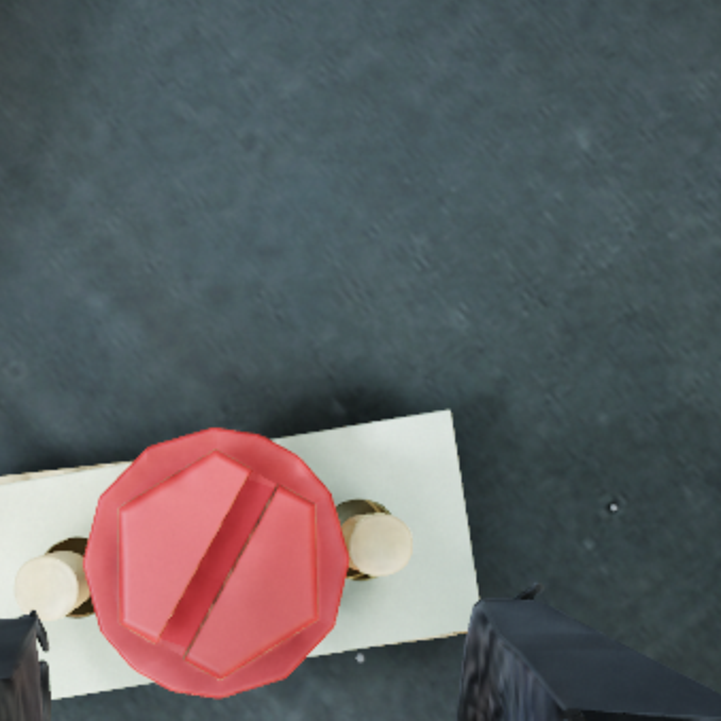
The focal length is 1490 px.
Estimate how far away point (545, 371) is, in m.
0.230
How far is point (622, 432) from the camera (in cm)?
22.9
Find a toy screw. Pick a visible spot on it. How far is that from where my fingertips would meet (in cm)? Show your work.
Where the fingertips would meet: at (255, 647), depth: about 13.6 cm
Toy screw: at (241, 558), depth: about 17.8 cm
Forward = object depth - fingertip depth = 17.8 - 13.6 = 4.2 cm
Right of the fingertips: about -0.1 cm
Down from the fingertips: about -0.2 cm
Total distance = sqrt(forward^2 + right^2 + down^2) = sqrt(4.2^2 + (-0.1)^2 + (-0.2)^2) = 4.2 cm
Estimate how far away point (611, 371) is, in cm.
23.0
